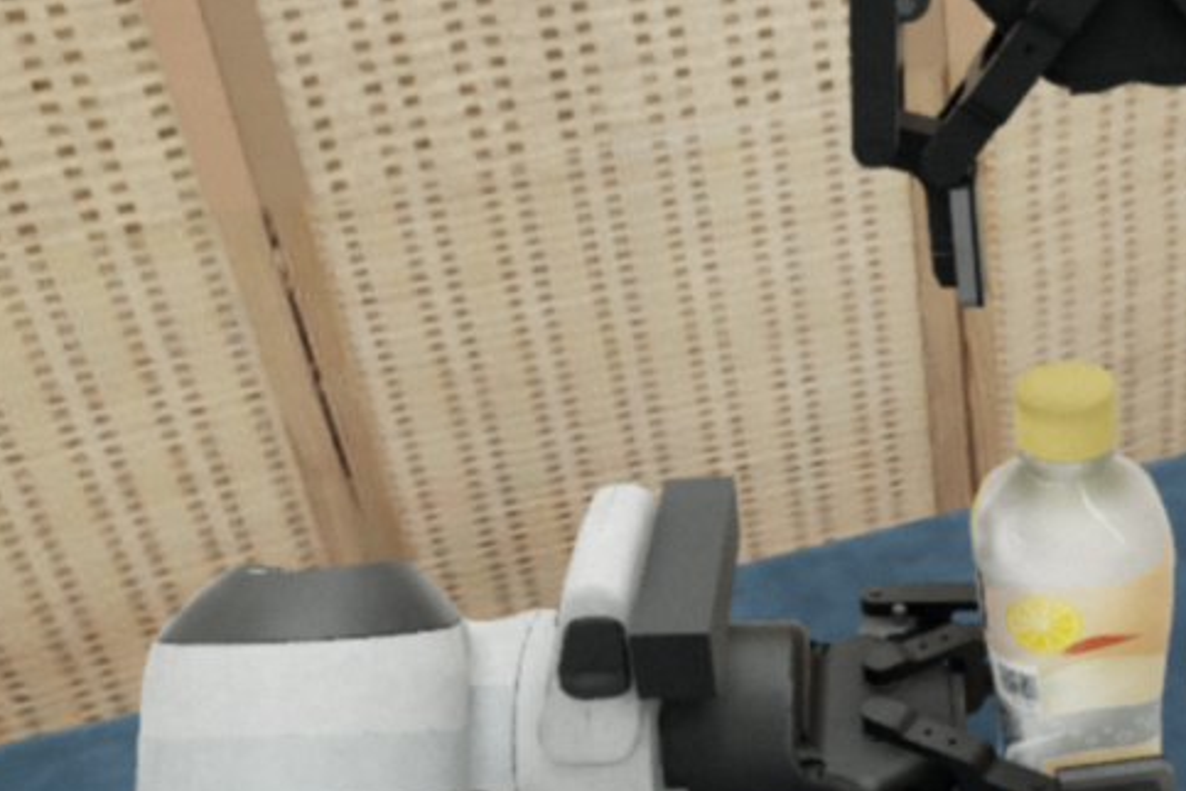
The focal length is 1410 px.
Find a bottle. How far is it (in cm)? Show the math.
Location: (1108, 578)
Opposite edges: (982, 617), (1173, 596)
Size in pixels = √((1173 − 982)² + (617 − 596)²) = 192 px
Actual size ≈ 5.8 cm
Depth = focal length × actual size / size in pixels = 1410 × 5.8 / 192 = 42.6 cm
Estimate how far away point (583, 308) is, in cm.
106.1
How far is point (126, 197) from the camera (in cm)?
94.3
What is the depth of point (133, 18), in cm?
90.0
